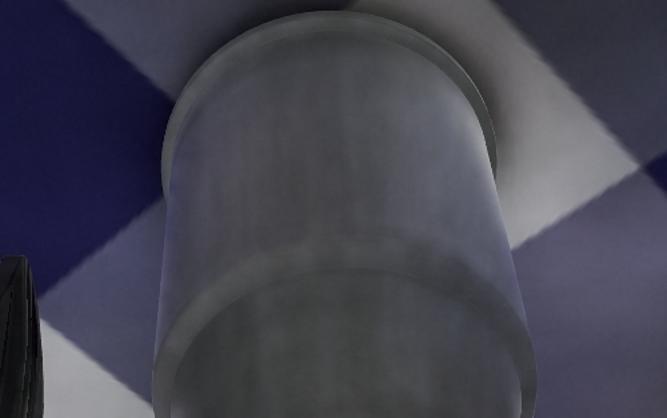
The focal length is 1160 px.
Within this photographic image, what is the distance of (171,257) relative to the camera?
0.409 ft

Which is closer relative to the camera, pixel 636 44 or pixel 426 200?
pixel 426 200

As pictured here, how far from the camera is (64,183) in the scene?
0.162 m

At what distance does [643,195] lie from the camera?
0.166 metres

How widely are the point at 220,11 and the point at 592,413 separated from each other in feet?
0.287

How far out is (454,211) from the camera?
0.118m

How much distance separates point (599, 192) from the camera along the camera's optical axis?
0.165 metres

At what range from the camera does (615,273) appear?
0.565 ft

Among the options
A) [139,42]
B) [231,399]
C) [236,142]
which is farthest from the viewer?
[139,42]

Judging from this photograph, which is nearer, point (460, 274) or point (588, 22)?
point (460, 274)

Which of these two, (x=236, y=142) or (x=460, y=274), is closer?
(x=460, y=274)

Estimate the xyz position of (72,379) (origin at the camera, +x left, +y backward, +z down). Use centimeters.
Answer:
(4.0, -17.9, 2.6)

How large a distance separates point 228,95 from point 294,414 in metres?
0.056

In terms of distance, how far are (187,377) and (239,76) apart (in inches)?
1.87

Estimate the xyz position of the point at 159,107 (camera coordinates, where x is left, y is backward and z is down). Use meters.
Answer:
(0.023, -0.156, -0.014)

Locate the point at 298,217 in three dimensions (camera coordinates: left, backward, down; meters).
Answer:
(0.003, -0.111, 0.001)

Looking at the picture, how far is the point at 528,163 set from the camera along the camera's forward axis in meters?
0.163

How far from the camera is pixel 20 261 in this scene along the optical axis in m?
0.118

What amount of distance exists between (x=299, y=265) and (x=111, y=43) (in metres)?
0.058

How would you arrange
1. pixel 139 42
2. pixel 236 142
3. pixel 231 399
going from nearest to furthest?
pixel 231 399
pixel 236 142
pixel 139 42

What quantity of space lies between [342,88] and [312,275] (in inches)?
1.33

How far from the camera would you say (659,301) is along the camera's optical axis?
17.5 centimetres
